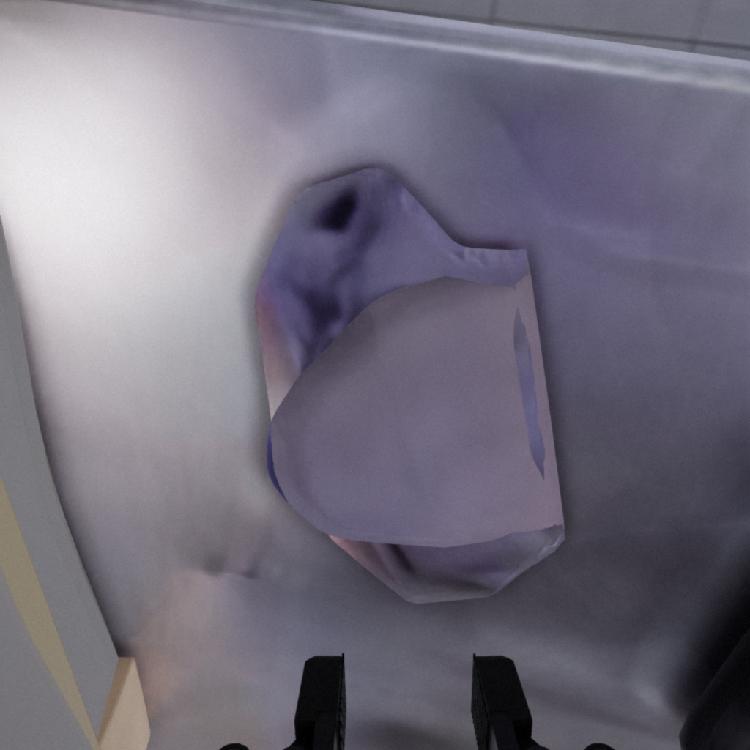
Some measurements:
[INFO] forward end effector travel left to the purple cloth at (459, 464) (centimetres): 7
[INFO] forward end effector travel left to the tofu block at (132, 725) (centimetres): 11
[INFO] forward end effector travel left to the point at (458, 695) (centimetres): 13
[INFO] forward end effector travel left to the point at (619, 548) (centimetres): 9
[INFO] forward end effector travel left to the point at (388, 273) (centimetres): 6
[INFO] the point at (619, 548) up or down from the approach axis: down
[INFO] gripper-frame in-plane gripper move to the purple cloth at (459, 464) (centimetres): 2 right, 2 up
